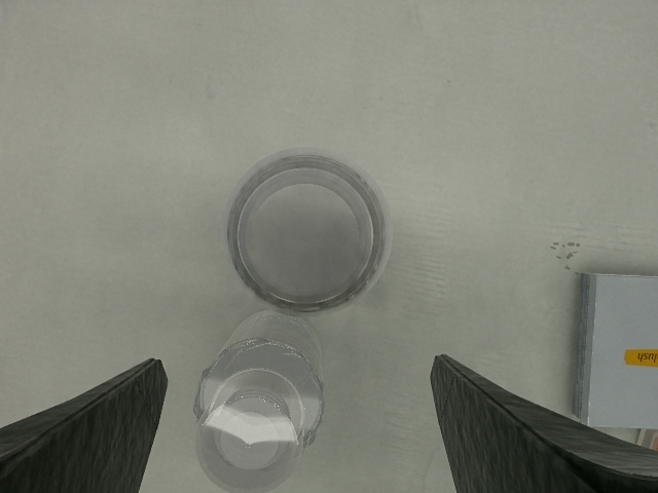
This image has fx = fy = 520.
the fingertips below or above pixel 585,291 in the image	below
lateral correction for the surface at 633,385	right
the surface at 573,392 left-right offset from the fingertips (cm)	right: 13.1
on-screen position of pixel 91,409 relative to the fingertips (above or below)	below
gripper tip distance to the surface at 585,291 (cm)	17.1
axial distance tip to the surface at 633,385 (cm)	4.5
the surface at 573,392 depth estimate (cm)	25.6
